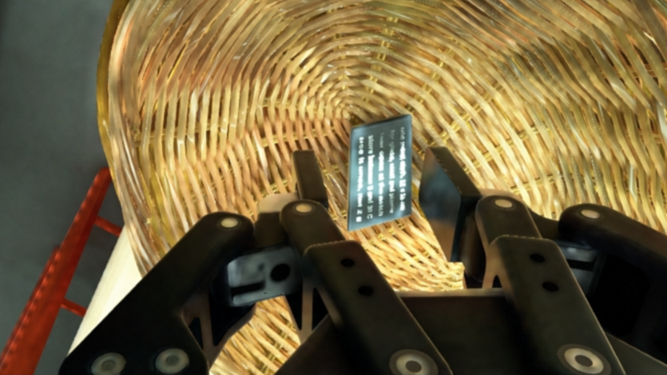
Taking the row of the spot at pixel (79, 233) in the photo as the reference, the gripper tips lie above it.
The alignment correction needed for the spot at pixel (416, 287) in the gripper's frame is 3.0cm right and 6.1cm down.
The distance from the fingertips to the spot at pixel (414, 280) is 6.8cm.
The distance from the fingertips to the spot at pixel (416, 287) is 7.0cm.
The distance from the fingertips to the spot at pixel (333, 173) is 1.7cm.
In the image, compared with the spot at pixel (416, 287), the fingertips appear higher.
